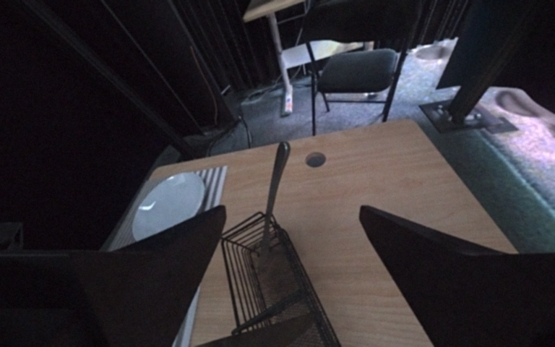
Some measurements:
Query: Could you figure out which of pixel <84, 214> and the black wire cutlery holder at <321, 333> is farther away?
1: pixel <84, 214>
2: the black wire cutlery holder at <321, 333>
Result: 1
Query: Please report the distance between the lens and the silver utensil at <285, 152>.
1: 5.4cm
2: 9.3cm
3: 16.2cm
Result: 3
Query: Pixel <298, 223> is how far from the camera?
1: 33.4cm
2: 65.7cm
Result: 1
Query: Check whether the distance from the camera to pixel <372, 181> is below 20cm.
1: No
2: Yes
Result: 1
Query: How much distance separates the camera from pixel <550, 132>?
1: 278.6cm
2: 87.3cm
3: 156.0cm
4: 48.9cm
Result: 2
Query: What is the distance between the camera and pixel <69, 38>?
1: 23.4cm
2: 43.6cm
3: 81.2cm
Result: 3
Query: How far is pixel <53, 170> from where the picture was taken?
1: 84.0cm
2: 142.7cm
Result: 1
